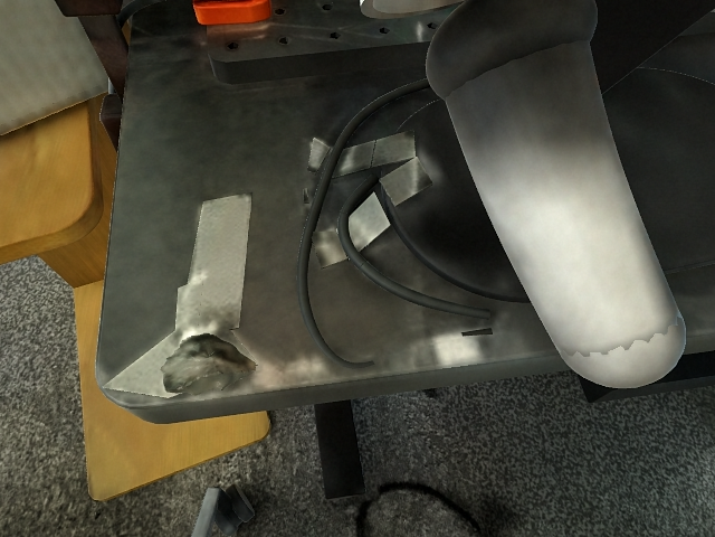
The hand controller @ (560, 253) lies at roughly 0.118 m from the camera.
Seen from the camera, point (393, 188) lies at a depth of 0.186 m.
Measured point to point, point (203, 437) and the hand controller @ (560, 253) are 0.849 m apart.
The distance from the camera to point (611, 25) comes out to 0.176 m.
Point (247, 111) lies at roughly 0.220 m from the camera.
Point (247, 111) lies at a distance from point (690, 195) of about 0.197 m.
The image puts point (415, 327) at a depth of 0.164 m.
